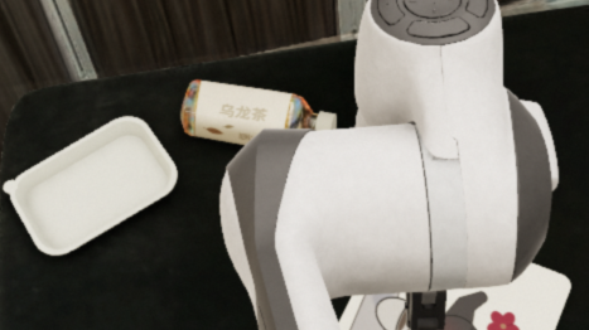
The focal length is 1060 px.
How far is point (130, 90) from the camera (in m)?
1.397
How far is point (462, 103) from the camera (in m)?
0.575
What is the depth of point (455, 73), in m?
0.577
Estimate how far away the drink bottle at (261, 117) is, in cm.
128.0
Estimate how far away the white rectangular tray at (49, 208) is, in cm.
128.0
